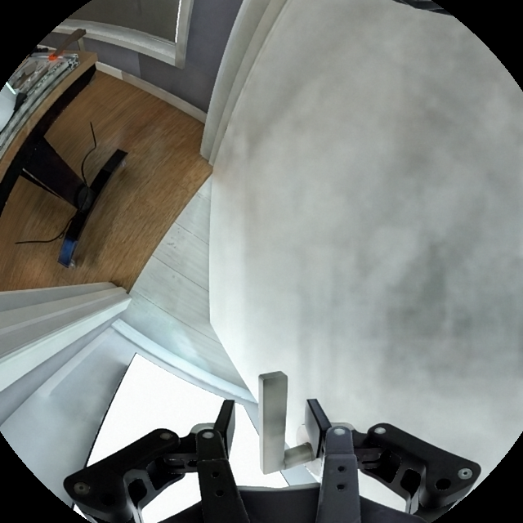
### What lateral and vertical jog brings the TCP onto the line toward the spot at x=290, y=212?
right: 2.8 centimetres / up: 17.2 centimetres

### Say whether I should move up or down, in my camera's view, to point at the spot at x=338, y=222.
up

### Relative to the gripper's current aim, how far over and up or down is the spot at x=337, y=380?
right: 5.9 centimetres / up: 0.2 centimetres

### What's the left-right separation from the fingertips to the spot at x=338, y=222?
right: 5.7 centimetres

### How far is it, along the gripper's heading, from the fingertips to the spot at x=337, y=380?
4.0 centimetres

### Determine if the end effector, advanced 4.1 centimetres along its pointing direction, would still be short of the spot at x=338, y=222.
no

